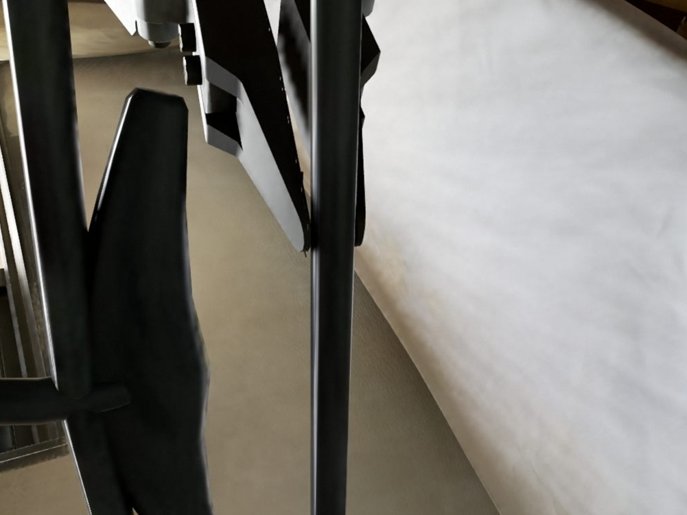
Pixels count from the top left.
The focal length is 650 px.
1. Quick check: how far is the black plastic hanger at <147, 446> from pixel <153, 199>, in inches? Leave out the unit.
1.7
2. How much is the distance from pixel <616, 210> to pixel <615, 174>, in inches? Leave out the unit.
0.8
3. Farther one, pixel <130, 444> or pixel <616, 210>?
pixel <616, 210>
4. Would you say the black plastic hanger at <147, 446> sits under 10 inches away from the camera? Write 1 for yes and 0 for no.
1
